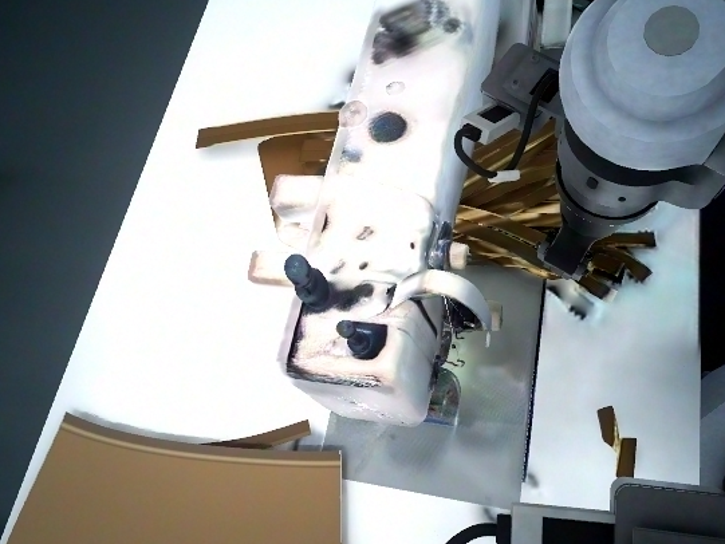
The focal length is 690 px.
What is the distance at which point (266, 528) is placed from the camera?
0.595 metres

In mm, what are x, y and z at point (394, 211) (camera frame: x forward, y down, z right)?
(423, -38, 20)

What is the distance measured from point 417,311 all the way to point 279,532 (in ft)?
0.940

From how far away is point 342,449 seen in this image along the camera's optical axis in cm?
62.0

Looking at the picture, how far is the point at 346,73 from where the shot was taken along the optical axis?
80.4 centimetres

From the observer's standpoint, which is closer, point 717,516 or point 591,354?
point 717,516

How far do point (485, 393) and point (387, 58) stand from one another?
0.302m

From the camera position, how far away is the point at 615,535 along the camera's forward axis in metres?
0.245

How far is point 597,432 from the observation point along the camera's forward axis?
1.891 ft

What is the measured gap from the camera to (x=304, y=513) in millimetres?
594

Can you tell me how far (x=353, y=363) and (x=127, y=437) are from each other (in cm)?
36.3

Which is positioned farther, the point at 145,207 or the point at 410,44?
the point at 145,207

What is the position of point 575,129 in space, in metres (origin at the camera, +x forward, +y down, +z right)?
(0.350, -0.073, 0.109)

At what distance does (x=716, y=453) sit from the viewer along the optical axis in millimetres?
941

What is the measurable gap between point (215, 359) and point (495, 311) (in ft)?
1.040

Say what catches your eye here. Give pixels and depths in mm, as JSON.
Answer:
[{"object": "brown strip", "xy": [610, 422], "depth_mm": 576}, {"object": "white sewing machine", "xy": [393, 282], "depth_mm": 404}]

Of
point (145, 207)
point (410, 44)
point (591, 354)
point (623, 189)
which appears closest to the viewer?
point (623, 189)

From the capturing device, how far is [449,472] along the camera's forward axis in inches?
23.25
